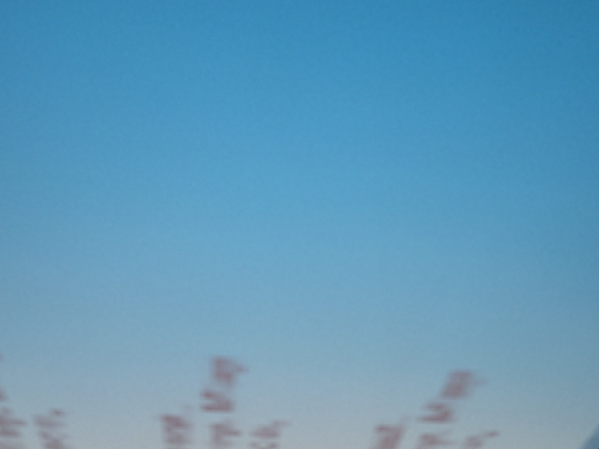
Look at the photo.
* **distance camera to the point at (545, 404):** 3.7 cm
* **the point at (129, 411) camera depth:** 3.7 cm
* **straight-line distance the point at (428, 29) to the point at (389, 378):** 2.3 cm
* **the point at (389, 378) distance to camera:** 3.5 cm
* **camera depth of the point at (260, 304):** 3.0 cm
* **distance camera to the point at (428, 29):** 2.1 cm
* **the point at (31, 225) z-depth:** 2.6 cm
